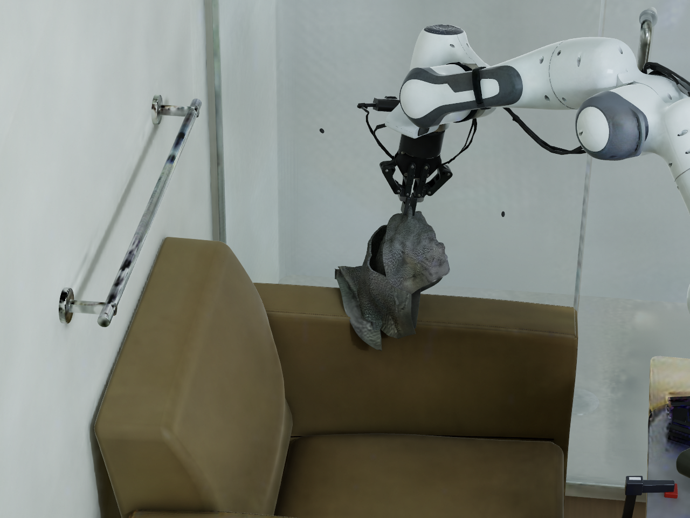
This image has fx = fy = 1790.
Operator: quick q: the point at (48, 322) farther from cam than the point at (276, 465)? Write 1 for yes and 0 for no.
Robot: 0
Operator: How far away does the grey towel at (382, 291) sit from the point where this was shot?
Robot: 10.4 feet
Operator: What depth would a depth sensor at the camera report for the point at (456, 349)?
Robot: 10.7 feet
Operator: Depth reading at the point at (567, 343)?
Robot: 10.6 feet
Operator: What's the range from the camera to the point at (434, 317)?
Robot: 10.7 feet
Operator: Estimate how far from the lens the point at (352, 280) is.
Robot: 10.9 feet
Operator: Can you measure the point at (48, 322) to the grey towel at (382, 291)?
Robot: 2.8 feet
